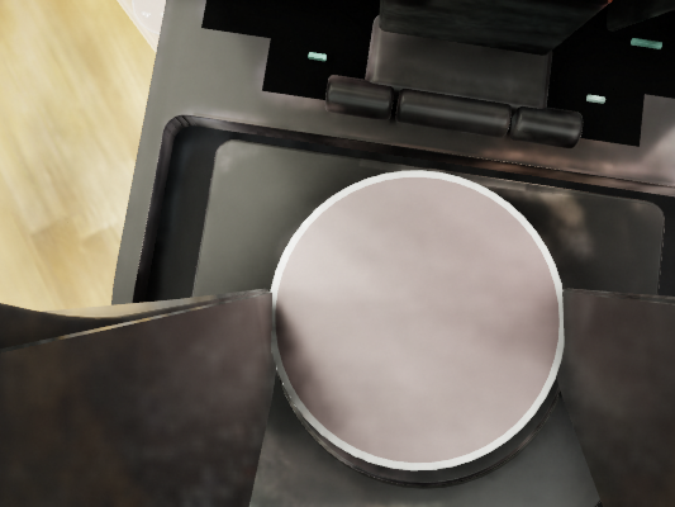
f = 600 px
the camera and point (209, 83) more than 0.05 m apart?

Yes.

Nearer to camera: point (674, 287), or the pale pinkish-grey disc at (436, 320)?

Of the pale pinkish-grey disc at (436, 320) and point (674, 287), the one nearer the lens is the pale pinkish-grey disc at (436, 320).

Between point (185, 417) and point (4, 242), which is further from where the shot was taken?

Of point (4, 242) and point (185, 417), the more remote from the camera is point (4, 242).

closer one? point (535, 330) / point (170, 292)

Comparing point (535, 330) and point (170, 292), the smaller distance from the camera belongs to point (535, 330).

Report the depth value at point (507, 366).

From the lens, point (507, 366) is about 0.10 m away.

